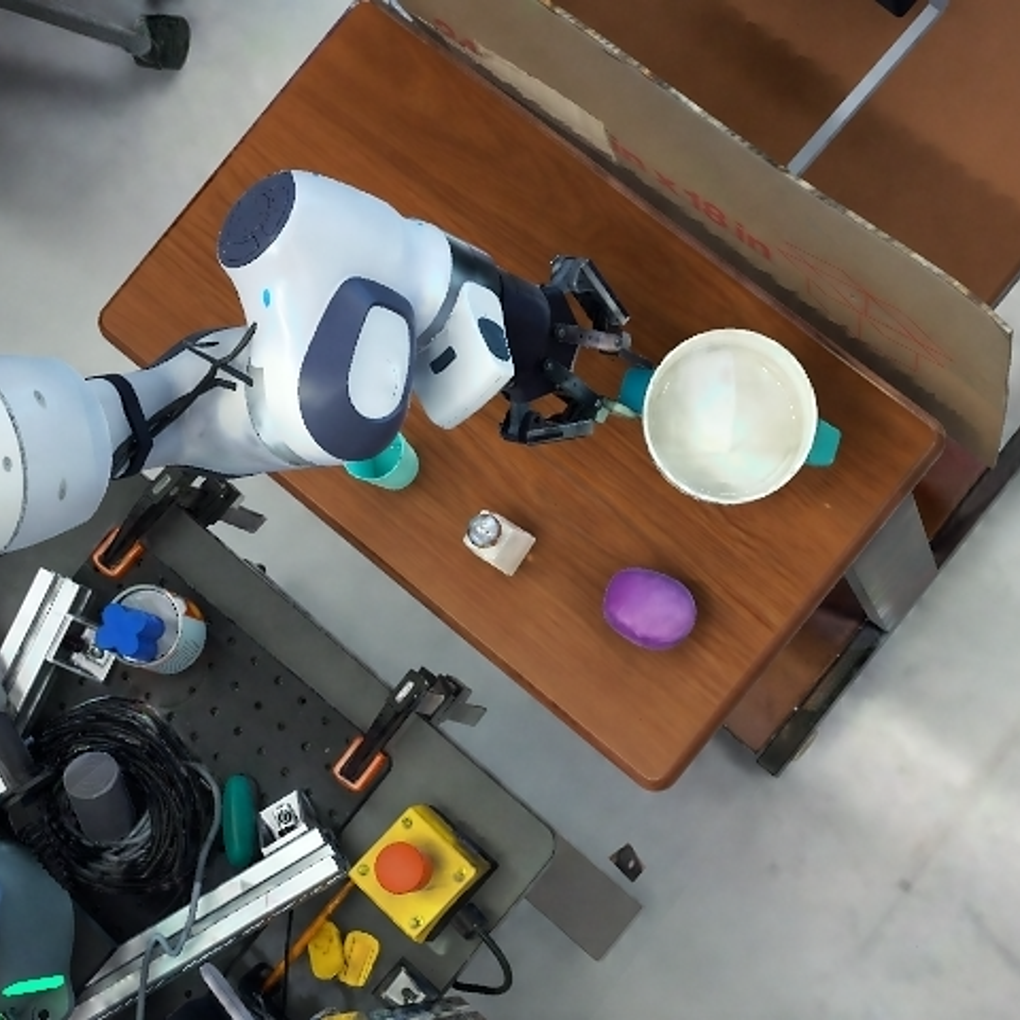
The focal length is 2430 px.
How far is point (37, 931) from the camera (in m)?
1.802
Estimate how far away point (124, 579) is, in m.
1.943
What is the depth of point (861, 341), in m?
1.875
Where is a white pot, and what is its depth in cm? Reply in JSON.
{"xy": [700, 406], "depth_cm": 178.7}
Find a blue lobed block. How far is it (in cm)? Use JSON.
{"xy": [126, 640], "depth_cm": 184.0}
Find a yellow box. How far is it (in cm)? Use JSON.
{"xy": [415, 857], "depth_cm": 176.8}
